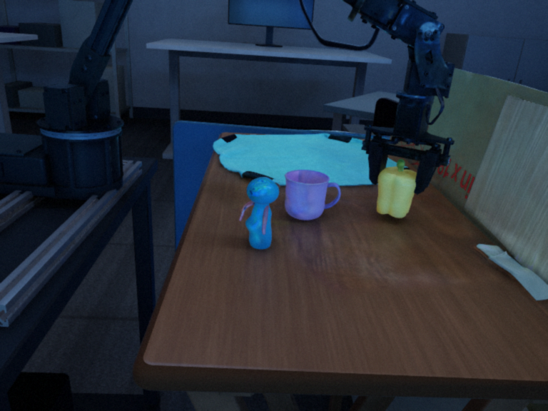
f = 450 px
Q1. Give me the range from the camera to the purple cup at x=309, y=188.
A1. 499 millimeters

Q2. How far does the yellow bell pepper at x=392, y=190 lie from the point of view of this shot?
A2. 516 millimeters

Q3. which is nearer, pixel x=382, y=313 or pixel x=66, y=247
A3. Pixel x=382, y=313

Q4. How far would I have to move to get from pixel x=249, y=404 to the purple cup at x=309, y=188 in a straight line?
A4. 841 millimeters

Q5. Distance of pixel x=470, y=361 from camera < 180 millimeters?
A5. No

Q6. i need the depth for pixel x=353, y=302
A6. 374 millimeters

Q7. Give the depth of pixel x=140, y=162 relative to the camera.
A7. 686 millimeters

